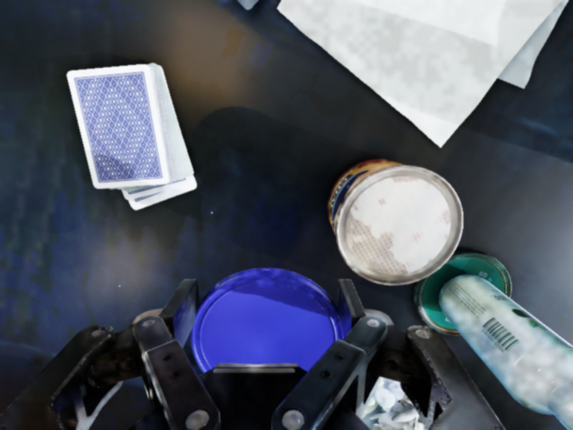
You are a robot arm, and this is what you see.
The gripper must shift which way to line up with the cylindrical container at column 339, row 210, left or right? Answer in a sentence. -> I'd say right.
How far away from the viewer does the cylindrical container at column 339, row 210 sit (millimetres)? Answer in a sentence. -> Its depth is about 198 mm.
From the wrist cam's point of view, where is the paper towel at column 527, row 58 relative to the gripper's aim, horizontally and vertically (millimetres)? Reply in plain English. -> 194 mm to the right and 143 mm up in the gripper's own frame.
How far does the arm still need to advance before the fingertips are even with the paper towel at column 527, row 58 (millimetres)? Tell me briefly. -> Estimated 87 mm.
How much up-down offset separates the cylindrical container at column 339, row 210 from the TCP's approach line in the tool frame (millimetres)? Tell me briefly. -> Should be 39 mm up.
